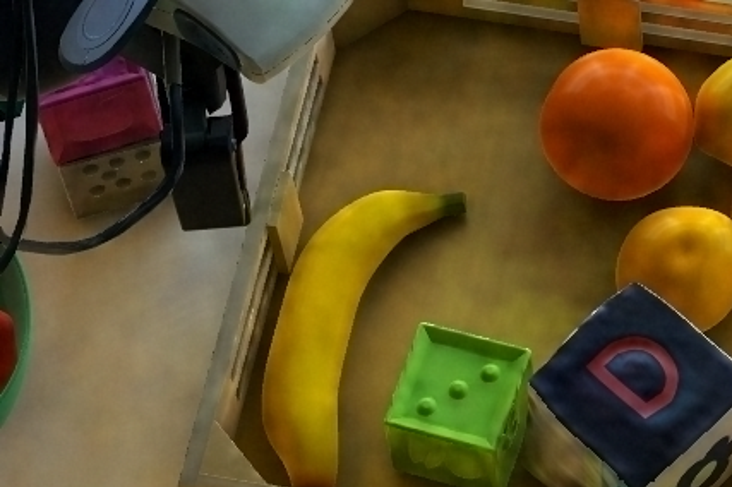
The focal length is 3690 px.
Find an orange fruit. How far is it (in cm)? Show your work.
Position in the image: (638, 120)
Opposite edges: (583, 193), (651, 57)
Size in the image = √((651 - 583)² + (193 - 57)²) = 152 px
True size ≈ 7.2 cm
Depth = focal length · true size / size in the image = 3690 · 7.2 / 152 = 174.8 cm
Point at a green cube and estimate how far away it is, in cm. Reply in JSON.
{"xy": [432, 407], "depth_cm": 167.8}
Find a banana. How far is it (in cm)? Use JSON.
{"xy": [321, 307], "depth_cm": 172.3}
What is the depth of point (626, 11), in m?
1.775
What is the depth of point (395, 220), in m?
1.752
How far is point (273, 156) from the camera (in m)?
1.741
